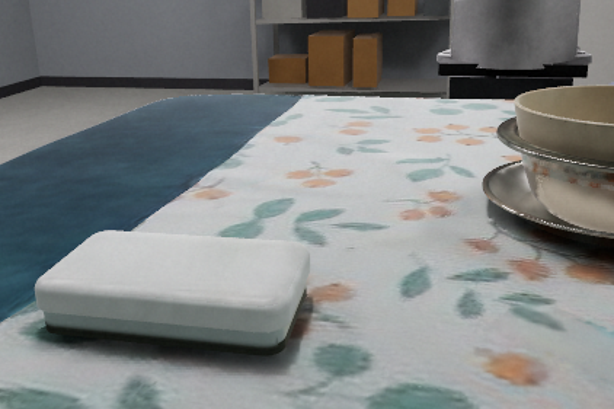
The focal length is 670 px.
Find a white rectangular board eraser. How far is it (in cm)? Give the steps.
Location: (114, 288)
Edge pixels: (42, 275), (303, 301)
Size in the image = sqrt((303 - 42)**2 + (301 - 275)**2) = 262 px
Real size ~ 10.9 cm
Distance = focal length * real size / size in the image = 670 * 10.9 / 262 = 27.9 cm
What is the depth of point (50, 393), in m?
0.237
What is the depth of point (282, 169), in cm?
48.0
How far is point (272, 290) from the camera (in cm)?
25.6
